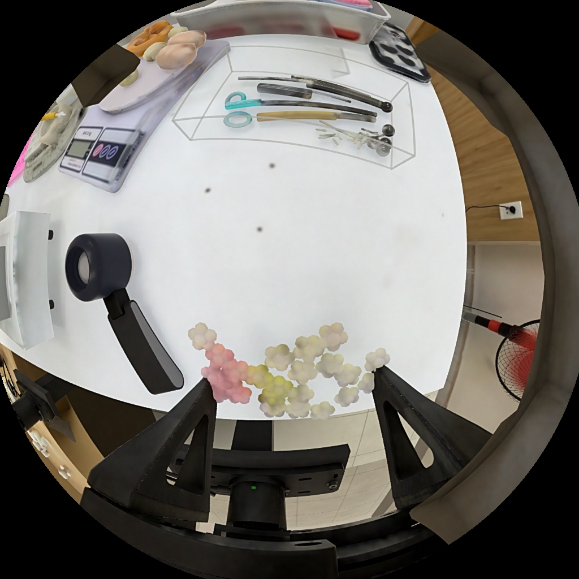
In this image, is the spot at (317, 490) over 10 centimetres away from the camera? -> yes
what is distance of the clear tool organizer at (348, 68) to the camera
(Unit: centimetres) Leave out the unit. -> 10.0
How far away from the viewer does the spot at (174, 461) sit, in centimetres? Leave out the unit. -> 16.3
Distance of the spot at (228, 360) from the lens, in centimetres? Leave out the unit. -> 8.7
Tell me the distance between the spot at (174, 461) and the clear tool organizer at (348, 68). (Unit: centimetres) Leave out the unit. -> 45.0
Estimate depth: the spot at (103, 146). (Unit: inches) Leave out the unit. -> 4.2
